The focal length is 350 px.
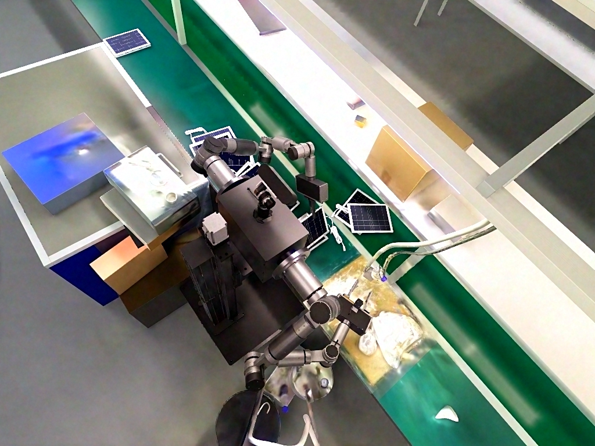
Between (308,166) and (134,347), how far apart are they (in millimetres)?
1510

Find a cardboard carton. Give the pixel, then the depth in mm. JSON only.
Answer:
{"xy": [132, 260], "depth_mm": 1672}

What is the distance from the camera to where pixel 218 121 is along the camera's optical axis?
78.17 inches

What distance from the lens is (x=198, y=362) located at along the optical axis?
2.065 m

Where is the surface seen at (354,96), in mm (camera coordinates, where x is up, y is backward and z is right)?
(559, -1563, 252)

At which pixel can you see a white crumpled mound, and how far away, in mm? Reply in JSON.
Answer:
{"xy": [395, 331], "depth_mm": 1561}

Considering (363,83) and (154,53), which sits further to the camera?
(154,53)

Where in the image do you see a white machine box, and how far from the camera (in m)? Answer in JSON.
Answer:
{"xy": [131, 183], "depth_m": 1.552}

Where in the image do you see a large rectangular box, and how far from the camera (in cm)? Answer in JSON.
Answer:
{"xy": [58, 163], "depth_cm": 162.5}

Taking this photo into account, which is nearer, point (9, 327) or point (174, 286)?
point (174, 286)

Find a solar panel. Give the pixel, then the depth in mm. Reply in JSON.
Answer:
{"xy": [366, 219], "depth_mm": 1792}

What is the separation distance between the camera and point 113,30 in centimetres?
220.2

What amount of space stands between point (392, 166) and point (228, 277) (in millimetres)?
717

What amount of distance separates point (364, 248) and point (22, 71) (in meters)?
2.107

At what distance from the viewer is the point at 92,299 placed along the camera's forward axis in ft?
7.039

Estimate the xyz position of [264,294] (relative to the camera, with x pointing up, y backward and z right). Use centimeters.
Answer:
(-39.4, -196.2, -18.2)

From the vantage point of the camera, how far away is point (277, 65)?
1627 mm

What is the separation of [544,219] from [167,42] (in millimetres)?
2268

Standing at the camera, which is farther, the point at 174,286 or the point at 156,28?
the point at 156,28

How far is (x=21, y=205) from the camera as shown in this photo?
161.6 centimetres

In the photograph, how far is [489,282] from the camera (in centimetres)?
126.2

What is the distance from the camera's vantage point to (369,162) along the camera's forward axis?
4.608 ft
